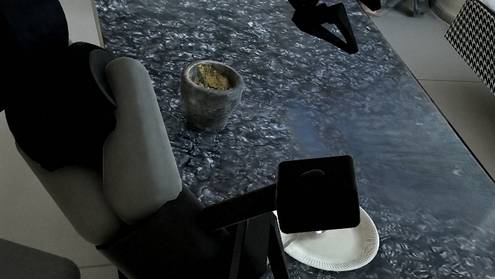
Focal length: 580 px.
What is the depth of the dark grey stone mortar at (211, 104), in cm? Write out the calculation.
Physical size ≈ 12.6 cm
Endpoints: (211, 60), (211, 131)
Apparent size = 131 - 60 = 71 px
Depth = focal length · physical size / apparent size = 580 · 12.6 / 71 = 102.9 cm
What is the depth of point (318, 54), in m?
1.367
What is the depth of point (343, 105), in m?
1.242
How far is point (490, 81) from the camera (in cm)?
200.6
